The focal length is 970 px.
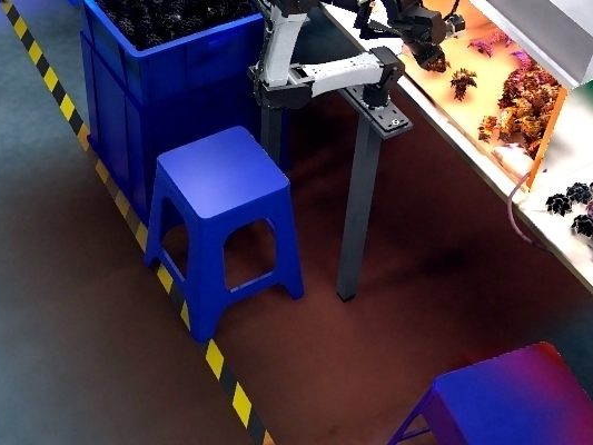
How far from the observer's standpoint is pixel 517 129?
2234 mm

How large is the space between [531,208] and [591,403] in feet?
1.50

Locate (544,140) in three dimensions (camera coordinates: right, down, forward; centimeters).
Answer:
(53.1, -17.5, 207.0)

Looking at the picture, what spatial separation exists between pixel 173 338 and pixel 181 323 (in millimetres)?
59

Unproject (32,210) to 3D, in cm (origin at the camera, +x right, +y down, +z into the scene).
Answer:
(-83.7, -3.7, 306.1)

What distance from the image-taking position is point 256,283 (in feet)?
8.96

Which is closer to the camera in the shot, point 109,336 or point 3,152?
point 109,336

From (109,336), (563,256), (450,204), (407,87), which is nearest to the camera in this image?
(563,256)

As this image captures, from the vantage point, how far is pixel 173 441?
100.38 inches

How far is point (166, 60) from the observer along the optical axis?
2.66 meters

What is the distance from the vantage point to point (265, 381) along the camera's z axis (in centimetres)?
268.8

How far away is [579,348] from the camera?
9.244 ft

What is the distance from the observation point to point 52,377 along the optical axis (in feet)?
8.72

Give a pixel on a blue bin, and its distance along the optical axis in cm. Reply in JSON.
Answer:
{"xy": [240, 37], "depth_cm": 275.5}

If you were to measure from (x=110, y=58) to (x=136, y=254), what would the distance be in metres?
0.60

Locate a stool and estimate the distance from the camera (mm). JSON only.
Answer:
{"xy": [224, 181], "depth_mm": 2555}

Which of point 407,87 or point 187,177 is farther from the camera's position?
point 187,177

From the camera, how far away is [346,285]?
2819 mm

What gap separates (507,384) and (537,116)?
2.074 ft
